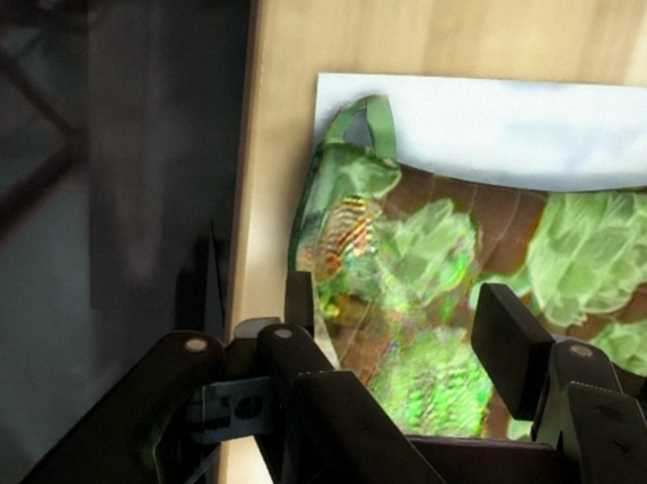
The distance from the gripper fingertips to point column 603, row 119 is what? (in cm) 18.1
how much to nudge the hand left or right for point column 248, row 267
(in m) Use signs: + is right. -0.051
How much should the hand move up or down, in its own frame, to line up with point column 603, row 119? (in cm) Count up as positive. 4.0
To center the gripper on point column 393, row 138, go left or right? right
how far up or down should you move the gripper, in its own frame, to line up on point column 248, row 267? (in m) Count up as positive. -0.029
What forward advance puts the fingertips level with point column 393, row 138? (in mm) 91
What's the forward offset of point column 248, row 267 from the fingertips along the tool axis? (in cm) 9.9
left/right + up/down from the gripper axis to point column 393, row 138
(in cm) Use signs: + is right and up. [1.4, 3.6]
